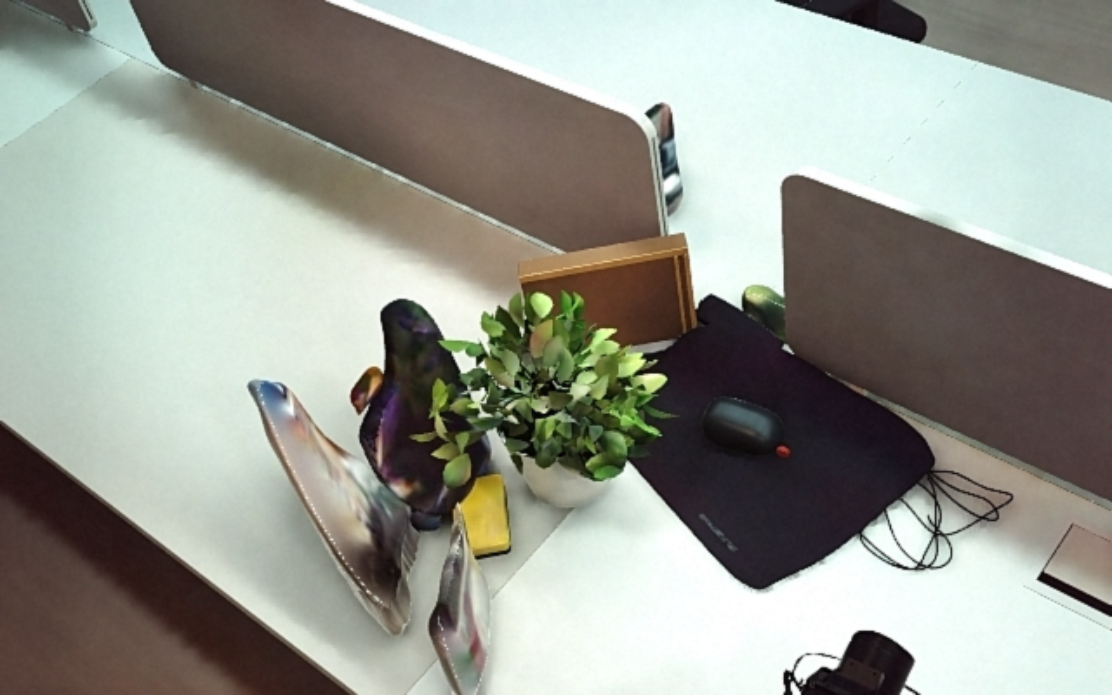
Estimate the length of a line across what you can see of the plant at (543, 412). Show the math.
Physical size ≈ 27.0 cm
Edges: (479, 323), (601, 493)
Apparent size = √((601 - 479)² + (493 - 323)²) = 209 px
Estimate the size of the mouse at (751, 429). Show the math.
Physical size ≈ 10.5 cm
Edges: (703, 413), (781, 439)
Apparent size = √((781 - 703)² + (439 - 413)²) = 82 px
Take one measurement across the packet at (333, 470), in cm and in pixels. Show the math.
Physical size ≈ 32.3 cm
Edges: (281, 382), (411, 599)
Apparent size = √((411 - 281)² + (599 - 382)²) = 253 px
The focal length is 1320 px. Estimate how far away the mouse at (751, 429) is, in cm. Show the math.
Distance = focal length × physical size / apparent size = 1320 × 10.5 / 82 = 169.0 cm
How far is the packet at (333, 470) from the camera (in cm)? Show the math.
Distance = focal length × physical size / apparent size = 1320 × 32.3 / 253 = 168.5 cm
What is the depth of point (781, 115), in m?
2.147
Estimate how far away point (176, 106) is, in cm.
242.9
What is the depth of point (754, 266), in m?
1.924
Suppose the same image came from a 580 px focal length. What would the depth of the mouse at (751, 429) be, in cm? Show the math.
Distance = focal length × physical size / apparent size = 580 × 10.5 / 82 = 74.3 cm
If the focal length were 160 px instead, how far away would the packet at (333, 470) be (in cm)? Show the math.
Distance = focal length × physical size / apparent size = 160 × 32.3 / 253 = 20.4 cm
